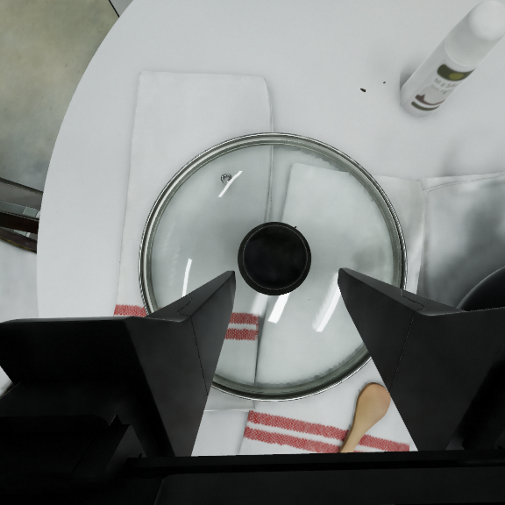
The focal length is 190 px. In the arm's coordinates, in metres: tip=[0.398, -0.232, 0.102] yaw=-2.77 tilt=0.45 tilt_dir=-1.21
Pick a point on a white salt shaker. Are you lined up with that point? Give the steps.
White salt shaker: at (483, 24)
Where the gripper would land: (284, 276)
Error right in the picture: about 0.147 m
Error up in the picture: about 0.177 m
Picture right, in the arm's axes = (cos(yaw), sin(yaw)) = (cos(-2.77), sin(-2.77)) = (-0.932, -0.363)
Picture up, in the arm's axes = (-sin(yaw), cos(yaw)) = (0.363, -0.932)
Move = error right * picture right + error up * picture up = 0.147 * (-0.932, -0.363) + 0.177 * (0.363, -0.932) = (-0.073, -0.218) m
New position = tip + move = (0.398, -0.232) + (-0.073, -0.218) = (0.325, -0.450) m
Distance to move = sqrt((-0.073)^2 + (-0.218)^2) = 0.230 m
Lined up (within 0.02 m)? 0.230 >= 0.02, so no
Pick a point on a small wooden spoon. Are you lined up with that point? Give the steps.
Small wooden spoon: at (363, 421)
Where the gripper would land: (284, 276)
Error right in the picture: about 0.072 m
Error up in the picture: about -0.133 m
Picture right, in the arm's axes = (cos(yaw), sin(yaw)) = (cos(-2.77), sin(-2.77)) = (-0.932, -0.363)
Picture up, in the arm's axes = (-sin(yaw), cos(yaw)) = (0.363, -0.932)
Move = error right * picture right + error up * picture up = 0.072 * (-0.932, -0.363) + (-0.133) * (0.363, -0.932) = (-0.115, 0.098) m
New position = tip + move = (0.398, -0.232) + (-0.115, 0.098) = (0.283, -0.134) m
Distance to move = sqrt((-0.115)^2 + 0.098^2) = 0.151 m
Lined up (within 0.02 m)? 0.151 >= 0.02, so no
